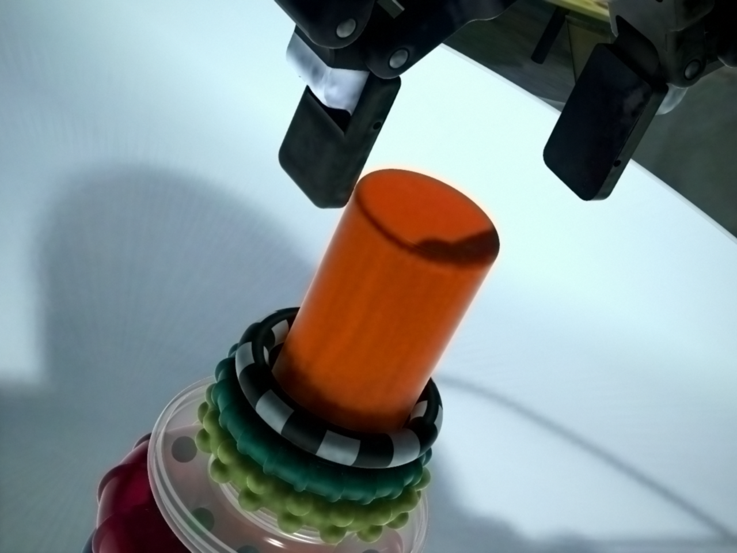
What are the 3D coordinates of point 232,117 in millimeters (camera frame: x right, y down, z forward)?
(-66, -78, 836)

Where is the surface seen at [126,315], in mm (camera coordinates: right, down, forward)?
(-96, 16, 675)

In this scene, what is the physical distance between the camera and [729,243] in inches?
37.12

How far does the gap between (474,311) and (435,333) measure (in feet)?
1.136

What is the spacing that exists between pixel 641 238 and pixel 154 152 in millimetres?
275

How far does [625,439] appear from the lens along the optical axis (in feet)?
2.443

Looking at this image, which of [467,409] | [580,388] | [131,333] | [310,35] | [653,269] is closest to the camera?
[310,35]

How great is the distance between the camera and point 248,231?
0.759 meters

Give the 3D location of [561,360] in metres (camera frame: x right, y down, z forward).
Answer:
(0.088, 0.038, 0.776)

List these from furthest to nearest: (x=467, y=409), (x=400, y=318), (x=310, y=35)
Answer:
(x=467, y=409), (x=400, y=318), (x=310, y=35)

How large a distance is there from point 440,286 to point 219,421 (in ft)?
0.245

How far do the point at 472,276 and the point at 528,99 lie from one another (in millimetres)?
576

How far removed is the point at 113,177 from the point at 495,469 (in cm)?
21.3

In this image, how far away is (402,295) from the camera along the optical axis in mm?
424

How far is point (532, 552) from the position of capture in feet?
2.154

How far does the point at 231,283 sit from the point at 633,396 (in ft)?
0.634

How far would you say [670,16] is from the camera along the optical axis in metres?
0.412

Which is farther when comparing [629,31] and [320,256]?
[320,256]

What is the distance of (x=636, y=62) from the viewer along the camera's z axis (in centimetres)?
44.0

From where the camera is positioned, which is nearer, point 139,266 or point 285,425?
point 285,425

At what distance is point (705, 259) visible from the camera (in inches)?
36.02

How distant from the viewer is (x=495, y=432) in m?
0.710

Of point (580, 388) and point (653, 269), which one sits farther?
point (653, 269)
